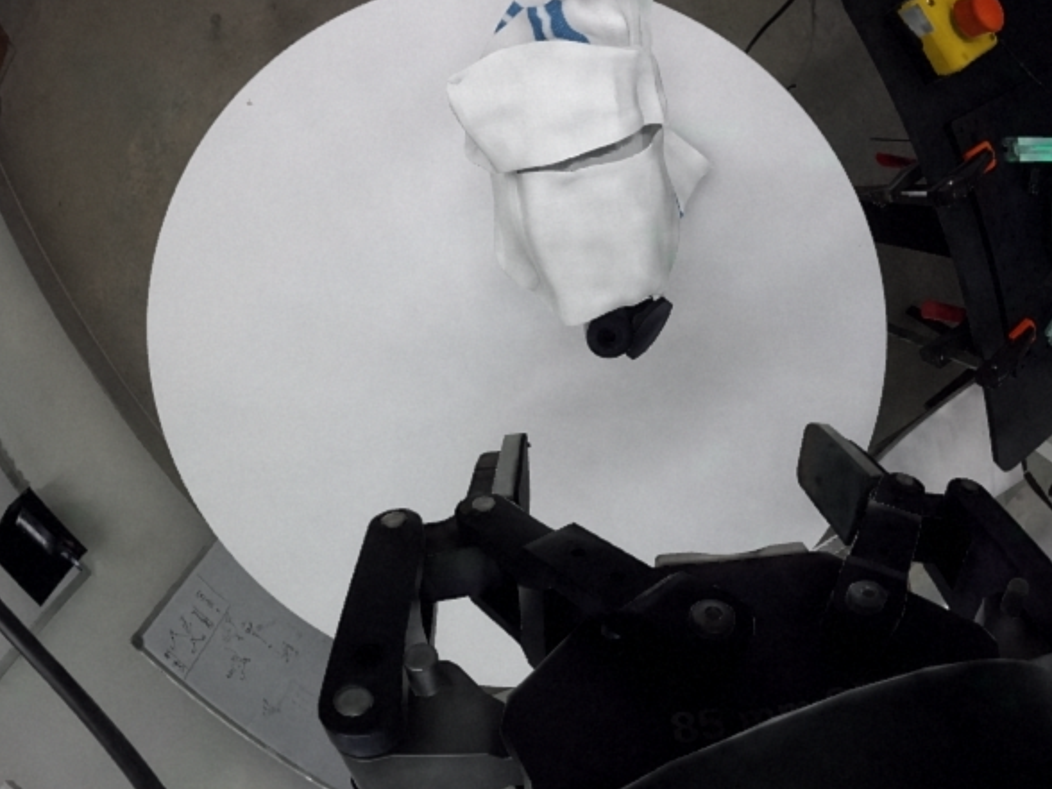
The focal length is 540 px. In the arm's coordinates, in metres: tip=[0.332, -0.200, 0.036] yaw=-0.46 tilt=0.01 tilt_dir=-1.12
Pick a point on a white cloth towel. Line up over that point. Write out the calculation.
White cloth towel: at (589, 115)
Spot straight below the gripper: (616, 337)
Error right in the picture: about -0.014 m
Error up in the picture: about 0.111 m
Picture right, in the arm's axes = (cos(yaw), sin(yaw)) = (cos(-0.46), sin(-0.46)) = (0.896, -0.444)
Picture up, in the arm's axes = (-sin(yaw), cos(yaw)) = (0.444, 0.896)
Move = error right * picture right + error up * picture up = -0.014 * (0.896, -0.444) + 0.111 * (0.444, 0.896) = (0.037, 0.106) m
Target = tip + move = (0.332, -0.200) + (0.037, 0.106) = (0.369, -0.094) m
Length of the move = sqrt(0.037^2 + 0.106^2) = 0.112 m
Lined up already (within 0.02 m)? 0.112 >= 0.02, so no
